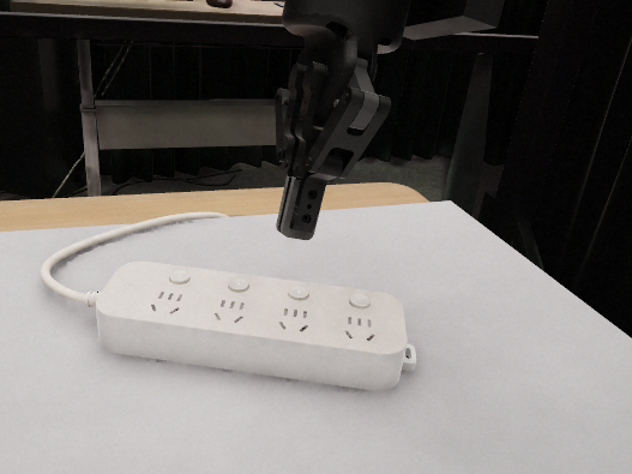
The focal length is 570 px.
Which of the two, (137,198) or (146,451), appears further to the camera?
(137,198)

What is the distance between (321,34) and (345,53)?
0.033m

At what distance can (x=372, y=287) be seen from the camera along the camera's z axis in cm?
47.7

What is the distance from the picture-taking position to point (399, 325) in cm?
37.8

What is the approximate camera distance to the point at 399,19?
332 millimetres

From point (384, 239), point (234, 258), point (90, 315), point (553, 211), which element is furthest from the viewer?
point (553, 211)

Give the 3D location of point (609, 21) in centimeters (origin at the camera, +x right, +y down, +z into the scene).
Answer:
(82.9, -61.6, 168.1)

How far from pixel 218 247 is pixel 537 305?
272 mm

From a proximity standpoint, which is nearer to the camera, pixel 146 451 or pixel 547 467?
pixel 146 451

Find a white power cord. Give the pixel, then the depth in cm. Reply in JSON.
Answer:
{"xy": [58, 287], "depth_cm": 39.7}

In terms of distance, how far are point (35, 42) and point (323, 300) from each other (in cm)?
185.2

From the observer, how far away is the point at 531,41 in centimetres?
143.2

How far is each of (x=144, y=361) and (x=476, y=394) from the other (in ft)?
0.706

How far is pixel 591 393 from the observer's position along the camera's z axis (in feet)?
1.287

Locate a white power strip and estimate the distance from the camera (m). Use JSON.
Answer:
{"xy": [247, 335], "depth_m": 0.353}

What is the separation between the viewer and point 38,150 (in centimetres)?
200.8

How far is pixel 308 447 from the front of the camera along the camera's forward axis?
1.057 ft

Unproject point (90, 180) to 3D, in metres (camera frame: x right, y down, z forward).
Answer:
(-0.707, -0.176, 1.728)

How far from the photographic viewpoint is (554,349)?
429mm
